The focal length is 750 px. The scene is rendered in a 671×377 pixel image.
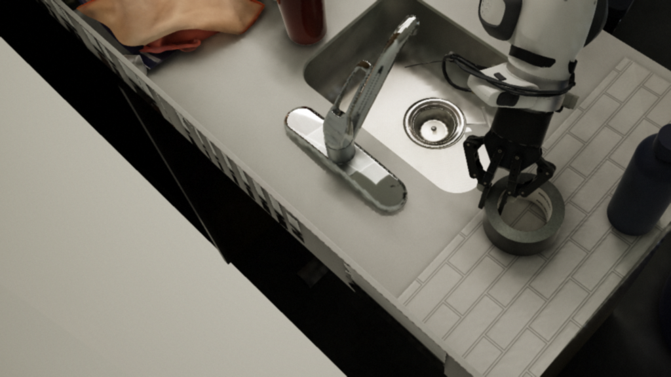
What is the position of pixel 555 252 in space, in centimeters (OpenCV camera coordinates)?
(32.4, 9.4, 109.7)

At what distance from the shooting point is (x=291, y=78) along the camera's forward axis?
51.04 inches

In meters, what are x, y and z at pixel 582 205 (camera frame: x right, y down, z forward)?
(0.374, 0.025, 1.128)

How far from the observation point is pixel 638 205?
1.018 meters

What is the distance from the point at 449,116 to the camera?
1.422 m

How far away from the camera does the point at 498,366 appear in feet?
3.372

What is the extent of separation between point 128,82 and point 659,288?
1.440 m

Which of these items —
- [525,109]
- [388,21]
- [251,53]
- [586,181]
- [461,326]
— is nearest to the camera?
[525,109]

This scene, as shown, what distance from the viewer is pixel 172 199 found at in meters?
2.221

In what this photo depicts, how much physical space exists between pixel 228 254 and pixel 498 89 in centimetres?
125.9

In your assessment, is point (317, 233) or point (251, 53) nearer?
point (317, 233)

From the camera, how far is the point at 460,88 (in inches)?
41.36

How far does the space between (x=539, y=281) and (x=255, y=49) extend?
63.6 cm

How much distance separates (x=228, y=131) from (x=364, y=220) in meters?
0.286

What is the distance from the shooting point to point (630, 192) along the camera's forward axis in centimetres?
101.0

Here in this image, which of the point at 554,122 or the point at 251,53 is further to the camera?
the point at 251,53

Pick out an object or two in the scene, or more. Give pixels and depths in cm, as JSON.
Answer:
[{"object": "sink drain strainer", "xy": [438, 123], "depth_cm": 143.8}, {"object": "faucet", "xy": [396, 46], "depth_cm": 113.5}, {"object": "dark blue bottle", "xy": [651, 175], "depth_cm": 95.0}]

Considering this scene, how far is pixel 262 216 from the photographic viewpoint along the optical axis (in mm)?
2072
